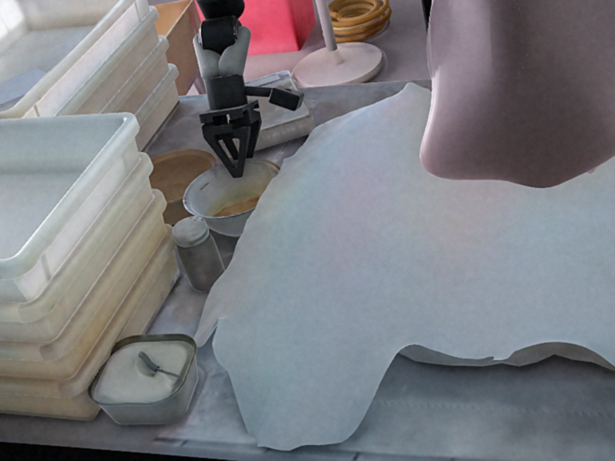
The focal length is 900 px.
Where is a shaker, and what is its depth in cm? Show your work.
Position in the image: (202, 275)
Endpoints: (185, 270), (220, 256)
Size in pixels = √((220 − 185)² + (270 − 256)²) = 38 px
True size ≈ 5.0 cm
Depth = focal length × true size / size in pixels = 900 × 5.0 / 38 = 118.4 cm
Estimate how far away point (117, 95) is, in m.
1.46
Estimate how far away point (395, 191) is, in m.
1.11
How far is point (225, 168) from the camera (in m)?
1.34
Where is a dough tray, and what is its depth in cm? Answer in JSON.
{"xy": [99, 247], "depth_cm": 106.3}
